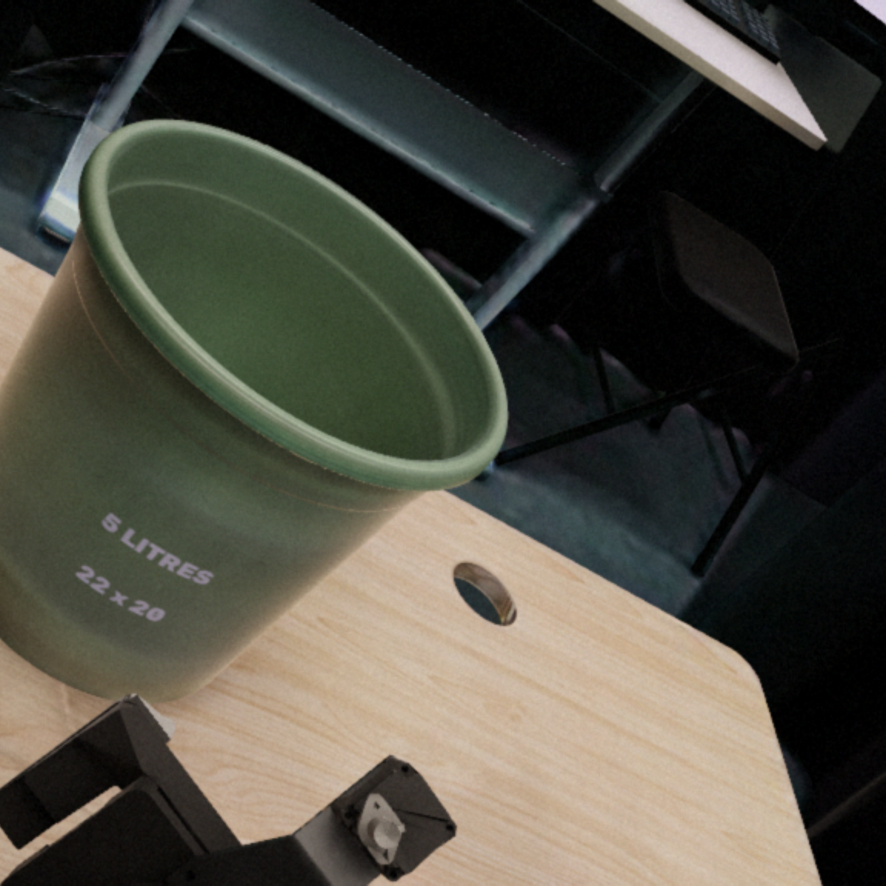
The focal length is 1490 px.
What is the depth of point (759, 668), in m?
2.20
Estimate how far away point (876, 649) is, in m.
2.21
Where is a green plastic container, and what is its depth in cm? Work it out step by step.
Pixel: (129, 408)
Opposite edges: (16, 351), (398, 513)
Span in the image = sqrt((398 - 16)^2 + (513 - 351)^2) = 415 px
True span ≈ 17.9 cm
Distance = focal length * true span / span in the image = 1490 * 17.9 / 415 = 64.3 cm
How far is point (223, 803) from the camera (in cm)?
69.0
